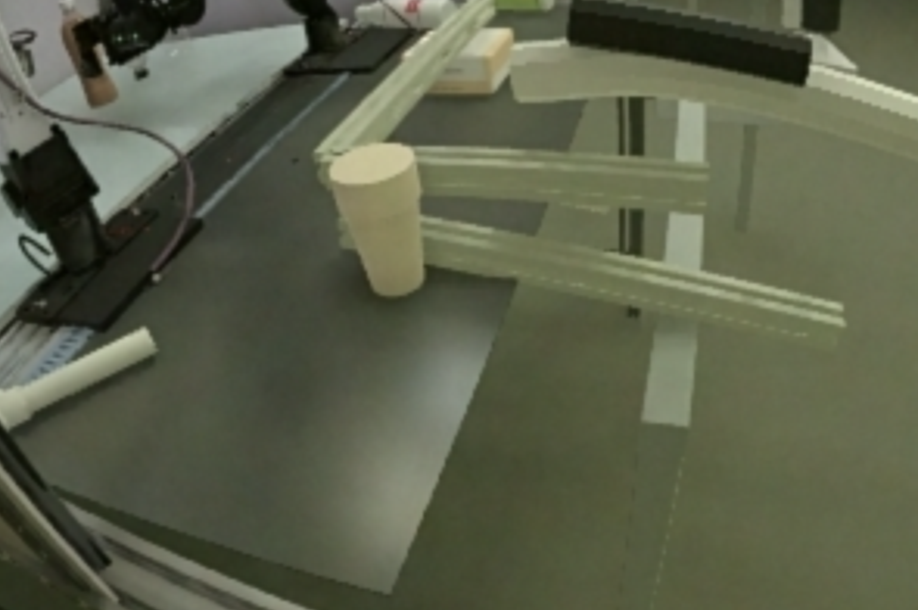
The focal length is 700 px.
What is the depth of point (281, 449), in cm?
47.7
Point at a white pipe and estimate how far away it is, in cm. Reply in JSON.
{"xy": [91, 365], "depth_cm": 54.8}
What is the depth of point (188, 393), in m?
0.536
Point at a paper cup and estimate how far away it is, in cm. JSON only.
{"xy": [381, 222], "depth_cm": 53.0}
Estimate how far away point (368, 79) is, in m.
1.011
